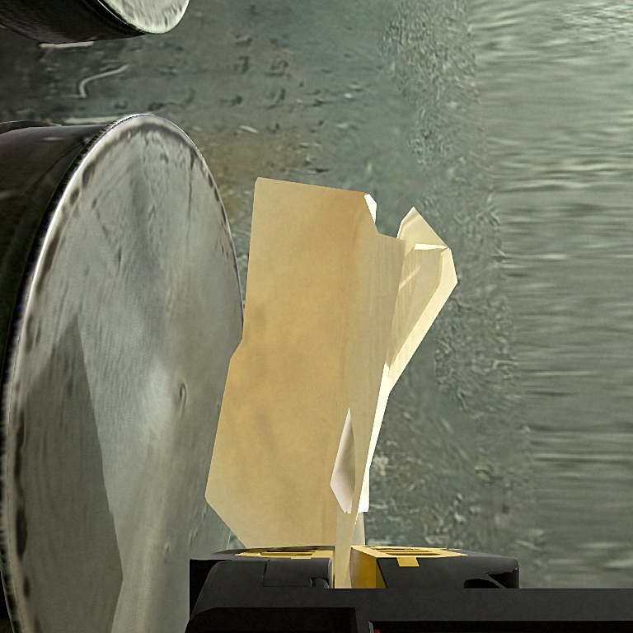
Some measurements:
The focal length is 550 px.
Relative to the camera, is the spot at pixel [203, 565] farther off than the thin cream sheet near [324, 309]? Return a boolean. False
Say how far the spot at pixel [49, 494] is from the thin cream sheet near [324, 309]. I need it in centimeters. 14.0 centimeters.
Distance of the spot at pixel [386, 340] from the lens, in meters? 0.117 meters.
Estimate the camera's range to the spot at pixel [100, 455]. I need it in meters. 0.282 meters.
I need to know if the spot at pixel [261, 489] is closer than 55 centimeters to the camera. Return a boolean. True
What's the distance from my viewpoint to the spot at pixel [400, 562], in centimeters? 9.7 centimeters.
